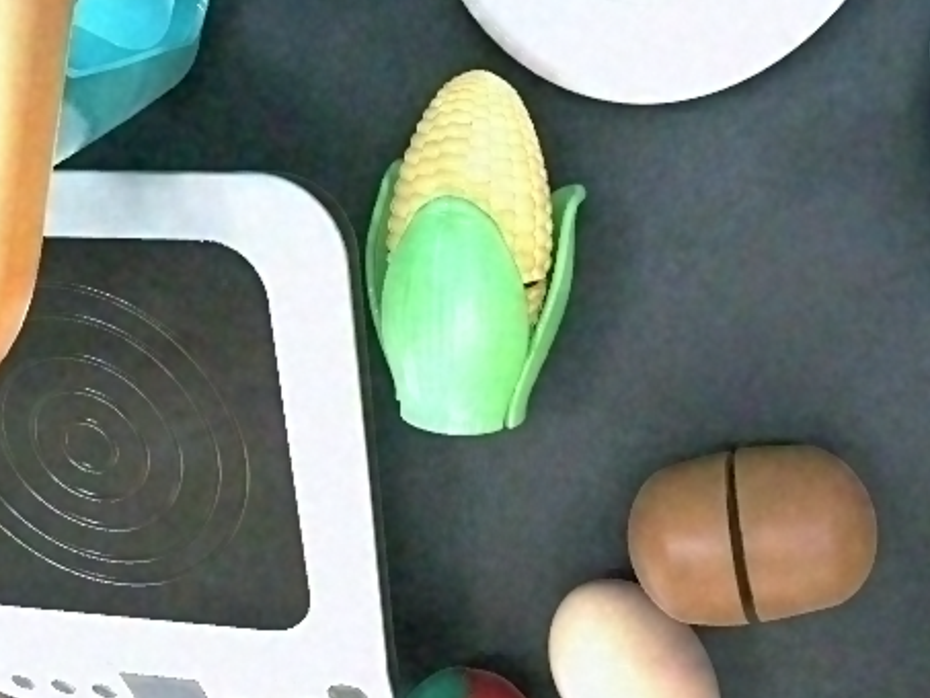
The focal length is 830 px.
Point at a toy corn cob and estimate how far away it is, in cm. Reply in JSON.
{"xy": [460, 333], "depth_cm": 17.8}
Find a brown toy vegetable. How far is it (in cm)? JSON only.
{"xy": [682, 506], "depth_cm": 20.0}
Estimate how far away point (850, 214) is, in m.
0.198
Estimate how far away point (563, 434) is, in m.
0.235
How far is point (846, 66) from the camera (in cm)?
18.5
